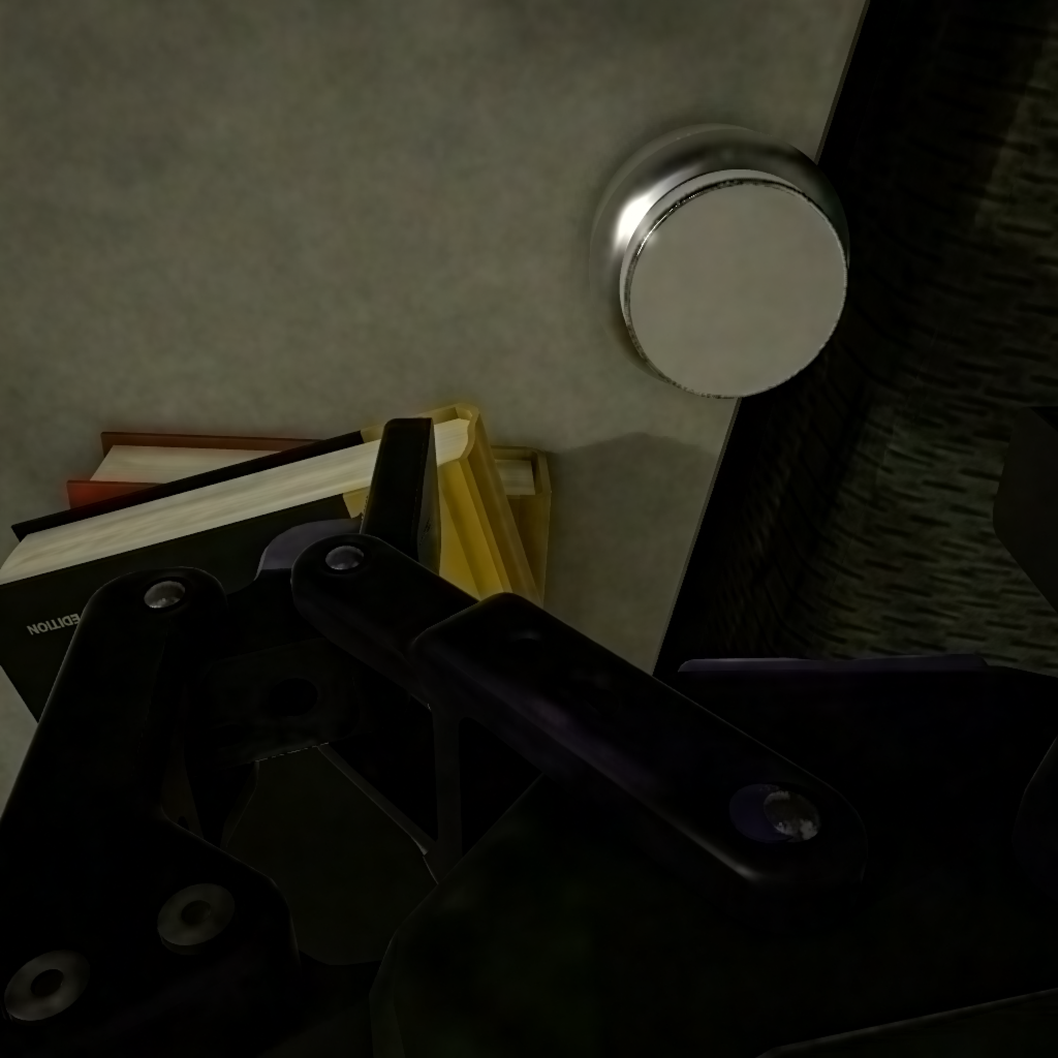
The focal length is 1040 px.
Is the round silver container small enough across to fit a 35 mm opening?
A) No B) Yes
A) No
